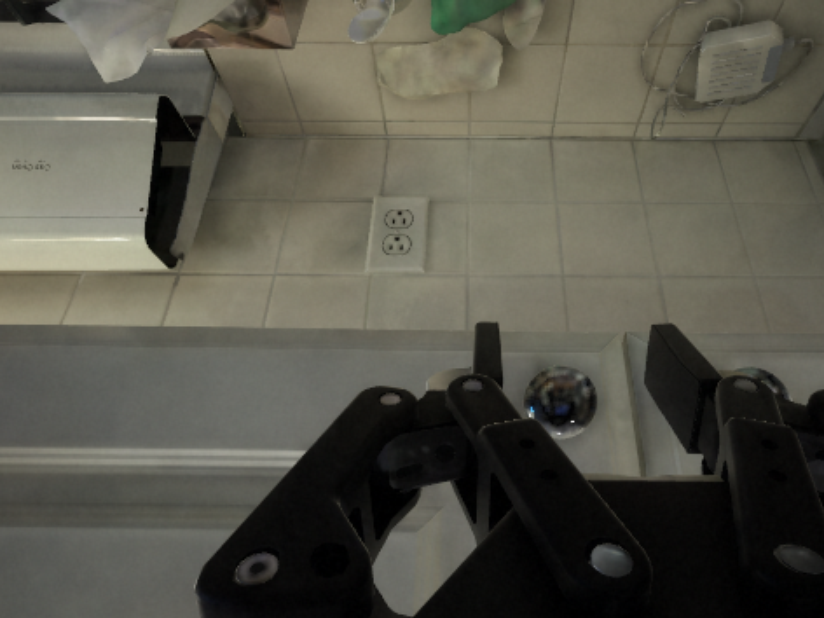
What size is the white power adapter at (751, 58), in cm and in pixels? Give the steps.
True span ≈ 9.7 cm
Endpoints: (698, 69), (787, 51)
Span in the image = √((787 − 698)² + (69 − 51)²) = 91 px
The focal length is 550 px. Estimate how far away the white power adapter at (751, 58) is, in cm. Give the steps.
Depth = focal length × true span ÷ span in the image = 550 × 9.7 ÷ 91 = 58.6 cm
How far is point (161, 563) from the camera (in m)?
0.20
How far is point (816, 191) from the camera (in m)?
0.70
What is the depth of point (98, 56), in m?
0.37
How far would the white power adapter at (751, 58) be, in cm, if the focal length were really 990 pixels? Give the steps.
Depth = focal length × true span ÷ span in the image = 990 × 9.7 ÷ 91 = 105.5 cm
